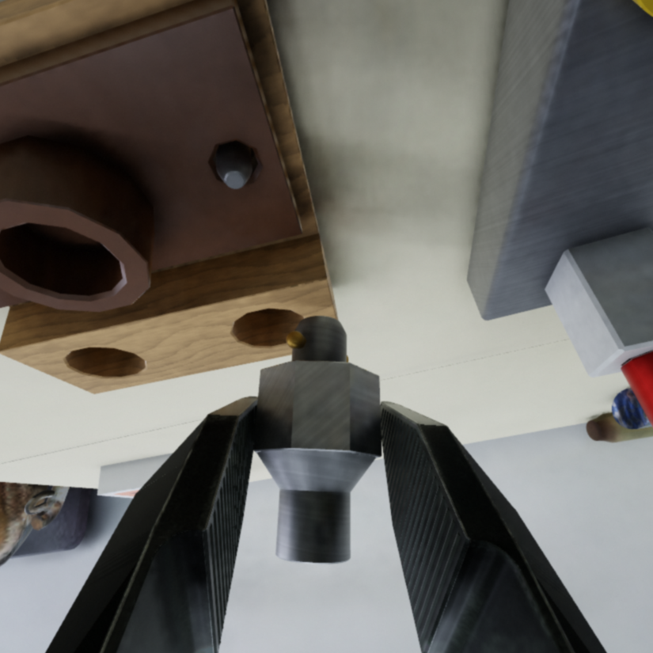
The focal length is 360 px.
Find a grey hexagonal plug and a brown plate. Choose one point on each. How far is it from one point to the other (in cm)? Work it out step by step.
Grey hexagonal plug: pixel (315, 410), depth ~ 7.8 cm
Brown plate: pixel (139, 115), depth ~ 7.0 cm
Difference across the image ~ 6.8 cm
Depth difference = 7.8 - 7.0 = 0.8 cm
Total distance = sqrt(difference across the image**2 + depth difference**2) = sqrt(6.8**2 + 0.8**2) = 6.8 cm
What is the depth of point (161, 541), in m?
0.04
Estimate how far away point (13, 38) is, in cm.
6.3
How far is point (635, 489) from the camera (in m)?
0.51
